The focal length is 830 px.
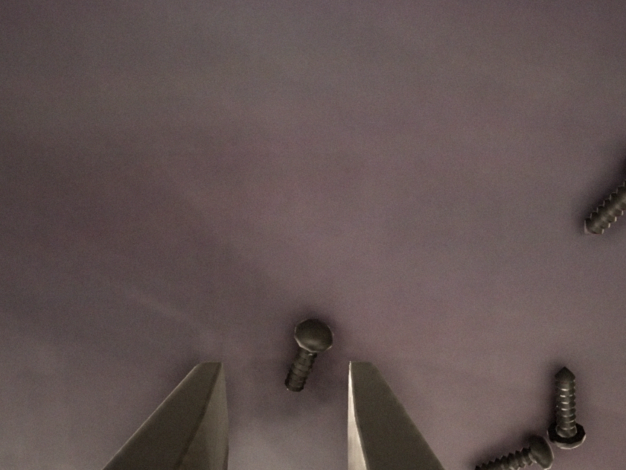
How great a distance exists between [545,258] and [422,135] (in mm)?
24

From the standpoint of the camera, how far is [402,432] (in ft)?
0.273

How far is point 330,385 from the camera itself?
11.5 cm

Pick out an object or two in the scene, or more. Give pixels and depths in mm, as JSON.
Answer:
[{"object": "screw", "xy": [315, 336], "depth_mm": 105}]

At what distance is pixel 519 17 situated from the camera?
0.287 ft

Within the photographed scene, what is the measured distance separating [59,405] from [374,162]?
0.185 feet

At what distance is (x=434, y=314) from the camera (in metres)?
0.109

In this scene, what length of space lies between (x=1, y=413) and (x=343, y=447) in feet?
0.158

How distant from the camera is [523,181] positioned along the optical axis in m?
0.098

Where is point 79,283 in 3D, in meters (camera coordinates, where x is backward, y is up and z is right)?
(-0.105, -0.006, -0.029)

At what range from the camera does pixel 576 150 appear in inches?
3.79

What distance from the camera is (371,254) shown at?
0.104 meters

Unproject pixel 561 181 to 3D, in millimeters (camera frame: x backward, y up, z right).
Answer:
(-99, 6, 30)

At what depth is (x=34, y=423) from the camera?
11.8cm

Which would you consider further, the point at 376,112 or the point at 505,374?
the point at 505,374

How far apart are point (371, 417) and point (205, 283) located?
0.030 meters

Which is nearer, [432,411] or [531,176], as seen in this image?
[531,176]
